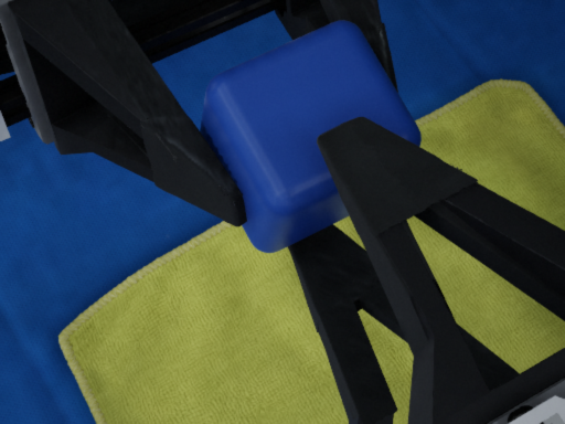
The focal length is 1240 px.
Q: Say which is nearer to the lens: pixel (360, 329) or pixel (330, 371).
A: pixel (360, 329)
Q: What depth would a depth sensor at the camera report for pixel (161, 329) (centimeters)? A rough figure will do.
A: about 61 cm
Q: I need to know which of pixel (93, 324) and pixel (312, 176) is farther from the camera.
A: pixel (93, 324)
Q: Checking: how far is pixel (161, 329) from pixel (360, 329) (centimeters)? A rough figure will do.
A: about 27 cm
Q: Which object lies further away from the lens, pixel (520, 145) or pixel (16, 42)?
A: pixel (520, 145)
Q: how far is pixel (312, 176) from pixel (520, 145) in real life
Measure in centimeters. A rough figure will do.
A: about 37 cm
Q: What's the distance between pixel (93, 324) and pixel (16, 42) (centimeters)? A rough figure will do.
A: about 27 cm
